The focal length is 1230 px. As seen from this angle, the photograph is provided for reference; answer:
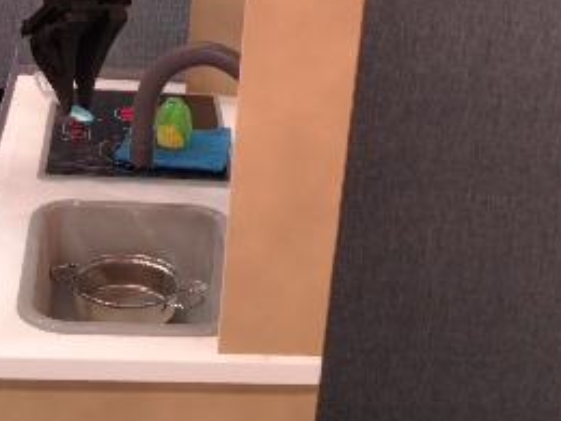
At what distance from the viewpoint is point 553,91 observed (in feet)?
5.480

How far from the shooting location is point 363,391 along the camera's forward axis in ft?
6.018

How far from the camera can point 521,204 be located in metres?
1.735

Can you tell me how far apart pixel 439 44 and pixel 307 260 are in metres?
0.781

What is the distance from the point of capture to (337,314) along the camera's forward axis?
1775mm

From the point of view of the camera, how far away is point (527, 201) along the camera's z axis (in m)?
1.735

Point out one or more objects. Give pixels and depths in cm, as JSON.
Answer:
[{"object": "silver metal pot", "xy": [130, 277], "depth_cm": 115.1}]

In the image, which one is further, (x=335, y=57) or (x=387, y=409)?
(x=387, y=409)

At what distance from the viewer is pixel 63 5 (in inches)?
47.15

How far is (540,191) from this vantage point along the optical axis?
1.730m

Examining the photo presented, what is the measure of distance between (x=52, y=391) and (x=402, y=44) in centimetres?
84.1

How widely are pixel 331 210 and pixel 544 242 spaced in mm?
934

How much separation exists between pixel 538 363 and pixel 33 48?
3.121 ft

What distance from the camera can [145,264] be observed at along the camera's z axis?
3.755 ft

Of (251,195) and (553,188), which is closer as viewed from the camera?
(251,195)

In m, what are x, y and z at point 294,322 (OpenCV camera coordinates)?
(0.011, 0.084, 0.932)

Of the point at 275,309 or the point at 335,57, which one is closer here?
the point at 335,57

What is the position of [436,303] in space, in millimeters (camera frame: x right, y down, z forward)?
(226, 134, 1786)
